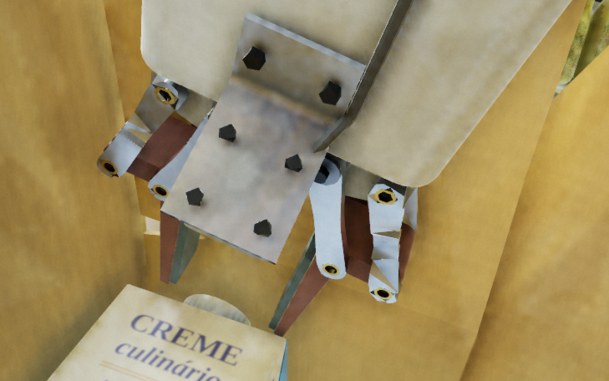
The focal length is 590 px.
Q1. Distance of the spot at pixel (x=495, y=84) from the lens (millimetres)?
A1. 120

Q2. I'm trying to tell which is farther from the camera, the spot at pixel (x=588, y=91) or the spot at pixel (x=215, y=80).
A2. spot at pixel (x=588, y=91)

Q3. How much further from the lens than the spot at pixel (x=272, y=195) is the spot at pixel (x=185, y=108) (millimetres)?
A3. 38

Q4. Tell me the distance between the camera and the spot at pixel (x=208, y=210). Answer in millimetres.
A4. 126

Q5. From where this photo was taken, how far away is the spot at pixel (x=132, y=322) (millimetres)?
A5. 238

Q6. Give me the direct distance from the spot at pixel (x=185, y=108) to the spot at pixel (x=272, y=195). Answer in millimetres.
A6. 52

